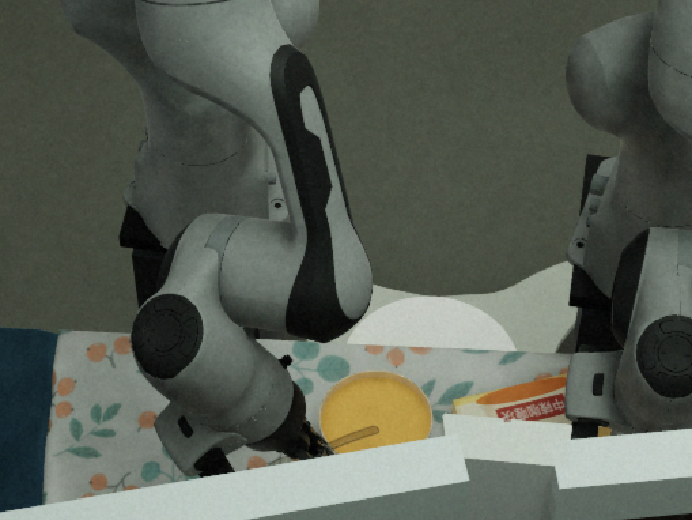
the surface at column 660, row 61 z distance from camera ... 1.70 meters
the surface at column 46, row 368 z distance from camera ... 2.19 meters
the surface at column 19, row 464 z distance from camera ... 2.12 meters
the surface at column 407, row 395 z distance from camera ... 2.11 meters
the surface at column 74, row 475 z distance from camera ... 2.11 meters
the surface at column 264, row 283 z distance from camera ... 1.75 meters
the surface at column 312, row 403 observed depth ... 2.16 meters
